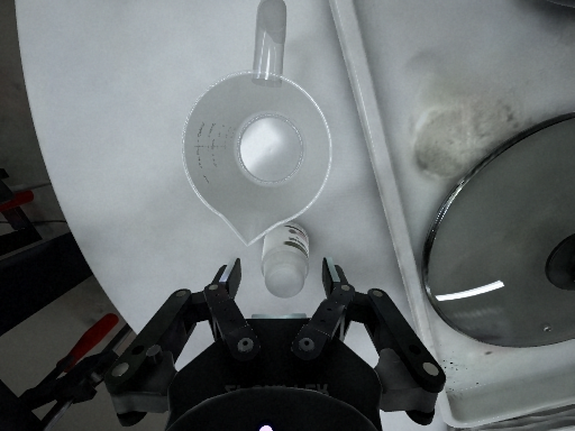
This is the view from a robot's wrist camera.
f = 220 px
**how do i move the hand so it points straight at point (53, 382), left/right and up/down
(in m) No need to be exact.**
Roughly 0.26 m left and 0.16 m down.

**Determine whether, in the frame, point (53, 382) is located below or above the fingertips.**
Point (53, 382) appears below the fingertips in the frame.

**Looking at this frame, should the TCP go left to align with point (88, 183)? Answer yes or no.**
Yes.

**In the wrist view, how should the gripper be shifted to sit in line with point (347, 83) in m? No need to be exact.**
Go 0.05 m right and 0.15 m up.

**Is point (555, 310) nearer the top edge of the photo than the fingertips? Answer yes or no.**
No.

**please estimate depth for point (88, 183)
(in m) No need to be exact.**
0.21 m.

